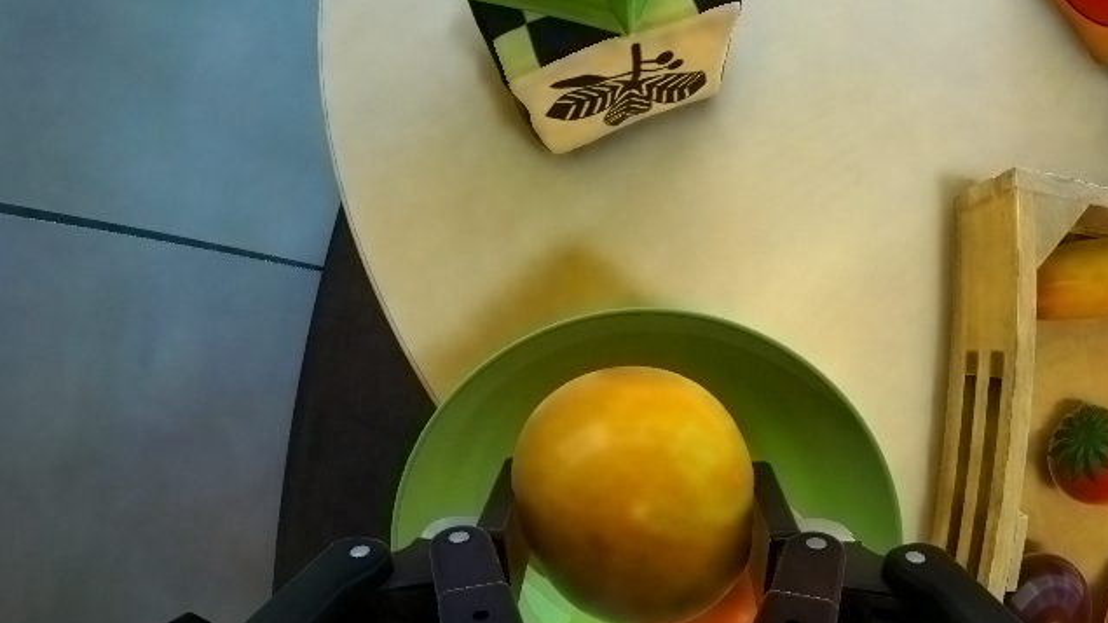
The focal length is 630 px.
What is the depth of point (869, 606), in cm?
10.9
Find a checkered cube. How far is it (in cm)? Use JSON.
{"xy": [585, 82], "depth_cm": 18.3}
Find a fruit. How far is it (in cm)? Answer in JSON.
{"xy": [601, 491], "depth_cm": 12.0}
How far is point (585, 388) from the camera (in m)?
0.136
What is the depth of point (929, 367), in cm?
25.2
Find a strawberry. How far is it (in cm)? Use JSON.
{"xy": [1089, 470], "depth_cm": 21.3}
